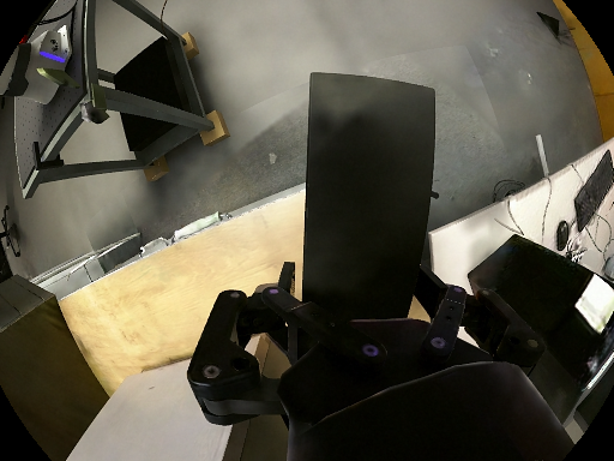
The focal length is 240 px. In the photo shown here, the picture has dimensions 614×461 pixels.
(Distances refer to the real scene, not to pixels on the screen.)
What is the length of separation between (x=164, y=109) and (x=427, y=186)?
811mm

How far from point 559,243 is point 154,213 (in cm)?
191.2

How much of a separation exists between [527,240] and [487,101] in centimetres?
104.9

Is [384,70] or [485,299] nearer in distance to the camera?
[485,299]

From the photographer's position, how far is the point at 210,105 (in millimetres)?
1042

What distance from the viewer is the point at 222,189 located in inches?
45.56

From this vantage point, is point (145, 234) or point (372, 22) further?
point (145, 234)

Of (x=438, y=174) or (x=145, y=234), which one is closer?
(x=438, y=174)

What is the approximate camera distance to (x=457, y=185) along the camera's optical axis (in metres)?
1.094

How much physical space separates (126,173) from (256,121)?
2.947 ft

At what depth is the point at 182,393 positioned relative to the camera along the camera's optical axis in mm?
215

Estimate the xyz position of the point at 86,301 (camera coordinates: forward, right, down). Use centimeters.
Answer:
(34.2, -48.2, 15.6)

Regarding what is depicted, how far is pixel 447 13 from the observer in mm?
809

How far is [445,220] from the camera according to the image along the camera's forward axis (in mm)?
1148

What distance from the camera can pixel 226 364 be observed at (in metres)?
0.063

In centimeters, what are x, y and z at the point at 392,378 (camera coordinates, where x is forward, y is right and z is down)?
(6.1, 2.7, 4.7)

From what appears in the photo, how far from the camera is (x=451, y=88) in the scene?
37.57 inches

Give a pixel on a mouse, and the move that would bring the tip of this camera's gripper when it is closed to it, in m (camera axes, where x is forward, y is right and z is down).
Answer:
[563,229], offset (0.279, 0.808, -0.031)
